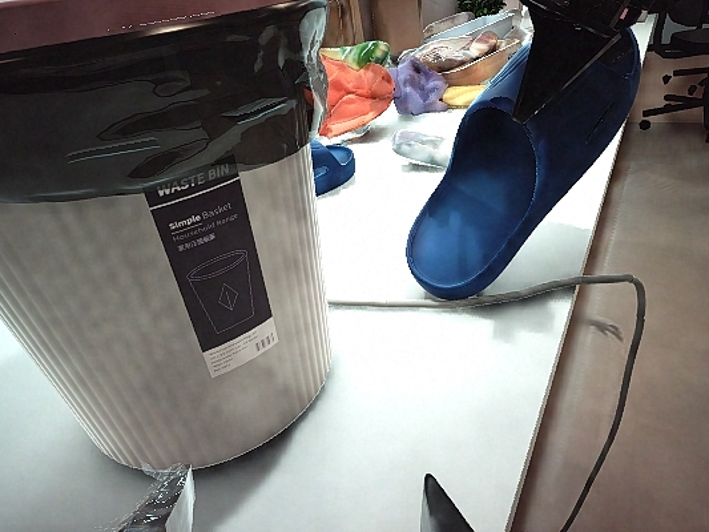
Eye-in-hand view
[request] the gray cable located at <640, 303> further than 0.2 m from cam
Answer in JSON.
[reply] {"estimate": true}
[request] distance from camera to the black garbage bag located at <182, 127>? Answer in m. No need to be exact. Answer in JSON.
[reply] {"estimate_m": 0.18}
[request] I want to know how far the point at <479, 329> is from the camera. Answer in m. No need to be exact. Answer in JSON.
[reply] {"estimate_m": 0.39}
